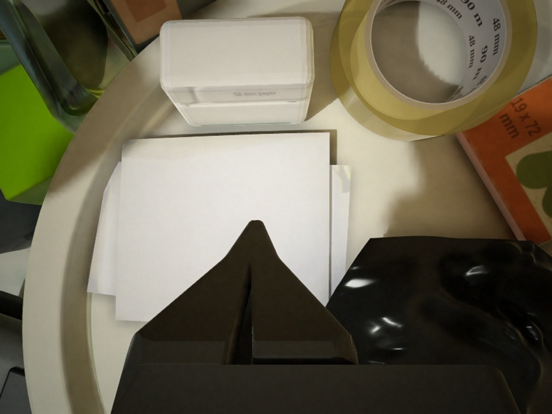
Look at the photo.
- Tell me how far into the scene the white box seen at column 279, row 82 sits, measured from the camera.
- 0.219 meters
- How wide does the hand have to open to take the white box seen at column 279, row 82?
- 0.078 meters
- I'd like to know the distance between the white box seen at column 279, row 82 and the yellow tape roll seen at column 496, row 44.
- 0.130 meters
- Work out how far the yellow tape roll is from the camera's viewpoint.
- 0.248 meters
